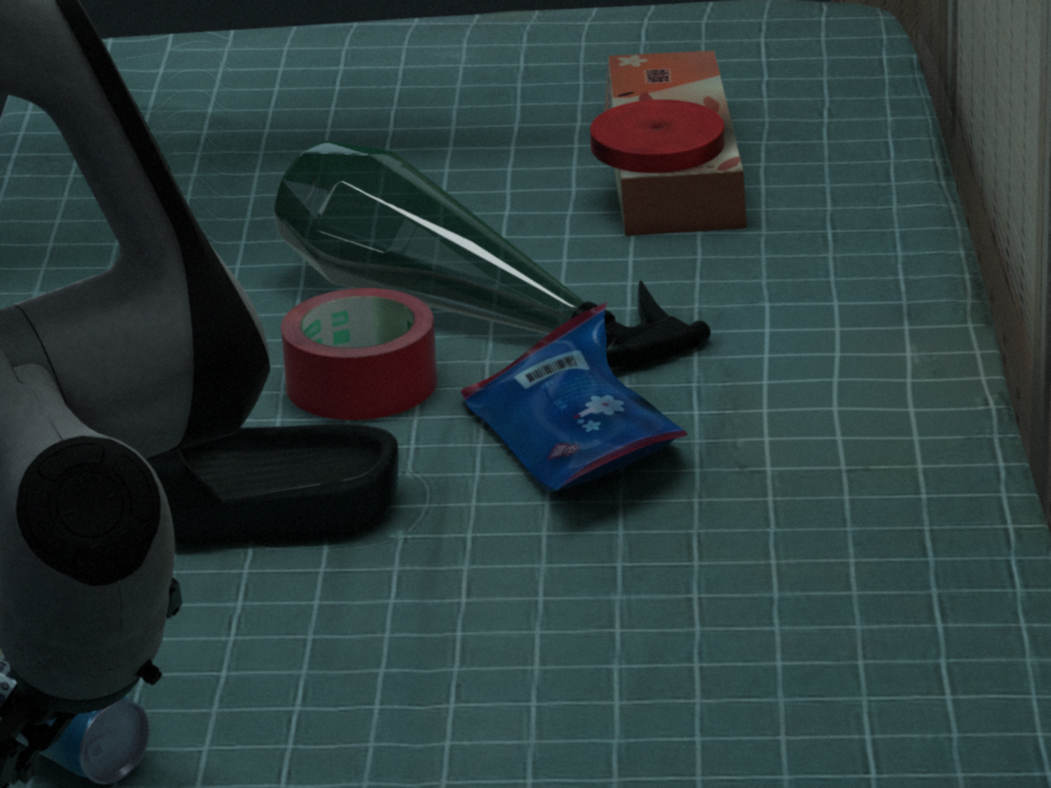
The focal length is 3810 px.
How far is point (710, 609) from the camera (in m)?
2.263
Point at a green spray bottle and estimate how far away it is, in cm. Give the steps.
Location: (427, 236)
Edge pixels: (292, 161), (496, 322)
Apparent span = √((496 − 292)² + (322 − 161)²) = 260 px
Real span ≈ 18.8 cm
Distance from the camera = focal length × real span ÷ apparent span = 3810 × 18.8 ÷ 260 = 275.5 cm
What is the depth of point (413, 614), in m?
2.273
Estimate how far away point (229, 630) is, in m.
2.266
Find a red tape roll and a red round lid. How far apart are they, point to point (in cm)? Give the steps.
Red tape roll: pixel (363, 345), depth ≈ 256.5 cm
Red round lid: pixel (656, 139), depth ≈ 271.8 cm
Offset in the image plane ≈ 25.2 cm
Depth offset = 271.8 − 256.5 = 15.3 cm
Straight-line distance = √(offset in the image plane² + depth offset²) = √(25.2² + 15.3²) = 29.5 cm
